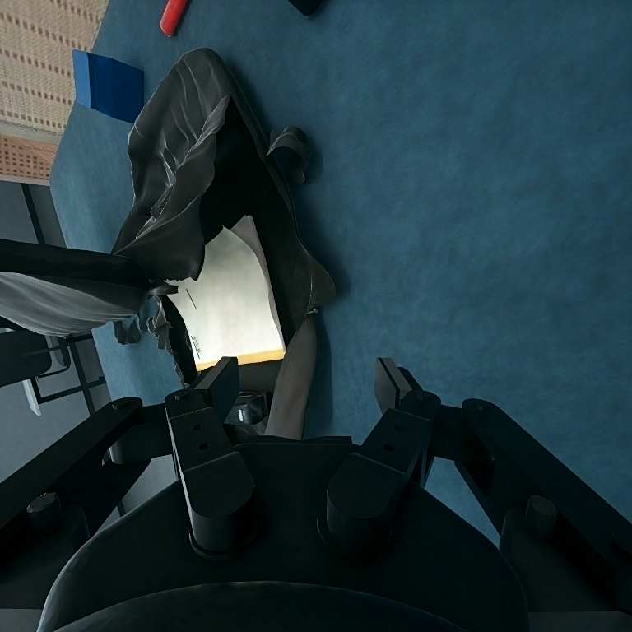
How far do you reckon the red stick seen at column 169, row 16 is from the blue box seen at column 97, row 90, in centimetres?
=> 13.2 cm
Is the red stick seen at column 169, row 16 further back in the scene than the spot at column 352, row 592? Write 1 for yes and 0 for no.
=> 1
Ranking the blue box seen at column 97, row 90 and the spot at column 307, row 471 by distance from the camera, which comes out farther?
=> the blue box seen at column 97, row 90
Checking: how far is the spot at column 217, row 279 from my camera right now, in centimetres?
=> 34.0 cm
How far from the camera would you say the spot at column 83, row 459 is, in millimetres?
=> 75 mm
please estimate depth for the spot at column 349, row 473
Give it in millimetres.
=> 60 mm
